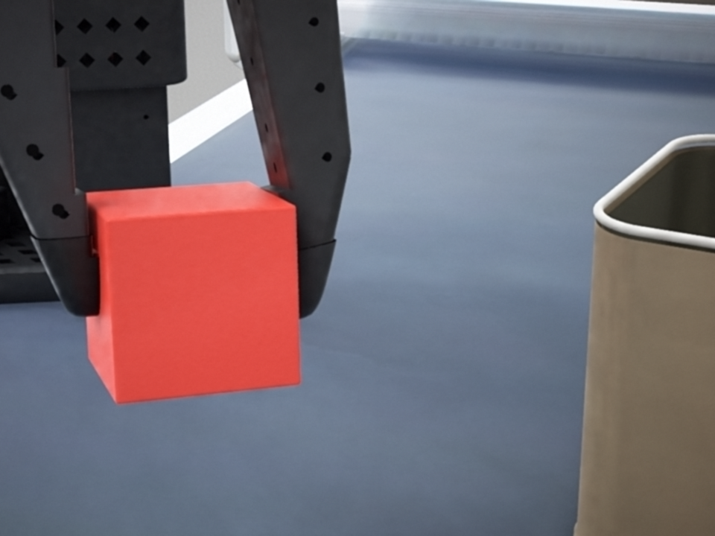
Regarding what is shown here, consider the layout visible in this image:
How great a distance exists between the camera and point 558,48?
757mm

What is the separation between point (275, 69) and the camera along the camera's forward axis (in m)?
0.238

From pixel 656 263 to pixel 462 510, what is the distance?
0.283ft

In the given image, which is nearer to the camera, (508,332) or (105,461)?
(105,461)

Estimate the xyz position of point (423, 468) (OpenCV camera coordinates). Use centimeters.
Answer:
(1.6, 5.0, 37.1)

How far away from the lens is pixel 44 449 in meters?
0.380

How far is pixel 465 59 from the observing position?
2.483 ft

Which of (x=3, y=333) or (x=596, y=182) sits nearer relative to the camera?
(x=3, y=333)

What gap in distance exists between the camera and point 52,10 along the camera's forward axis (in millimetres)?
226

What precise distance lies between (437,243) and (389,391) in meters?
0.119

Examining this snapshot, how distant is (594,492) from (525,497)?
36 millimetres

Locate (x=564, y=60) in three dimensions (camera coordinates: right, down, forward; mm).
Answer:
(103, -103, 746)

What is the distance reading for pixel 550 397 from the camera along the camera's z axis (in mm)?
408

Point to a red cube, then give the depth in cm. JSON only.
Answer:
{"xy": [196, 251], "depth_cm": 23.0}

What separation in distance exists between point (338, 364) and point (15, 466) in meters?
0.100

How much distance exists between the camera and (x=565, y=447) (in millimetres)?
381

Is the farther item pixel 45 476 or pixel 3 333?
pixel 3 333

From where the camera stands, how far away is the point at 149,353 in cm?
23.1
